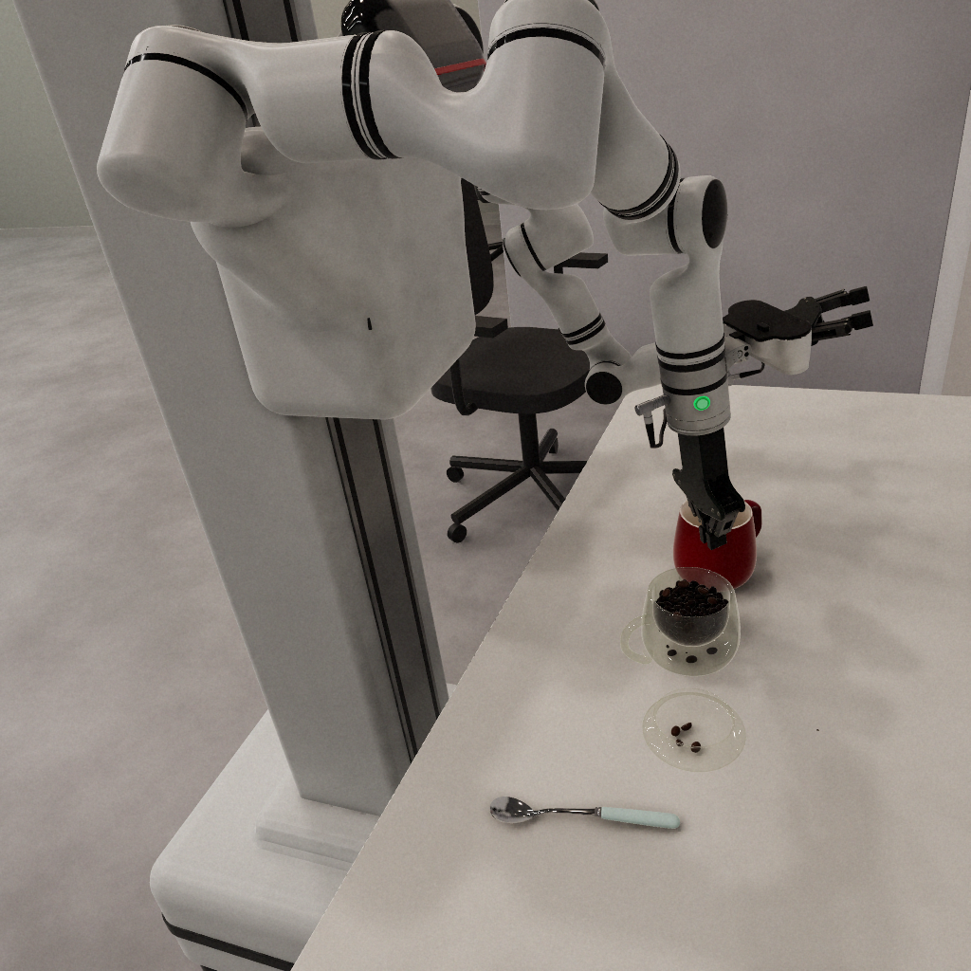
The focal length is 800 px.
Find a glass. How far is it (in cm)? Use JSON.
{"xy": [701, 640], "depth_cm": 75.9}
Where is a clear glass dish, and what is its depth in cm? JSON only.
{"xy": [719, 720], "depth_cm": 74.2}
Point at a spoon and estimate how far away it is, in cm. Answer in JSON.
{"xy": [514, 814], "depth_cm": 67.9}
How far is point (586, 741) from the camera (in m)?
0.74
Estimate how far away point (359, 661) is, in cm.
100.4
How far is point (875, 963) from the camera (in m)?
0.55
